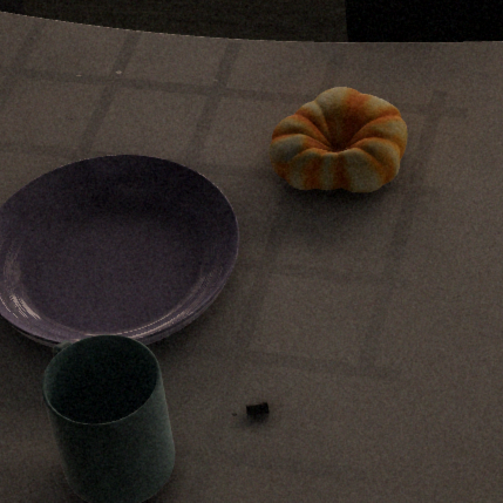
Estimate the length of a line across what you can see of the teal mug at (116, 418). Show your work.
Physical size ≈ 7.5 cm
Edges: (51, 430), (167, 410)
Size in the image = √((167 − 51)² + (430 − 410)²) = 118 px
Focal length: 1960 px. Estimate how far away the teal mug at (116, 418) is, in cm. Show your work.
Distance from the camera = focal length × physical size / size in the image = 1960 × 7.5 / 118 = 124.6 cm
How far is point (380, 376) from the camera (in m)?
1.36
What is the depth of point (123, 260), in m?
1.45
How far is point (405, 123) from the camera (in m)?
1.49
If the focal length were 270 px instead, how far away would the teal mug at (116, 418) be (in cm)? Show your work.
Distance from the camera = focal length × physical size / size in the image = 270 × 7.5 / 118 = 17.2 cm
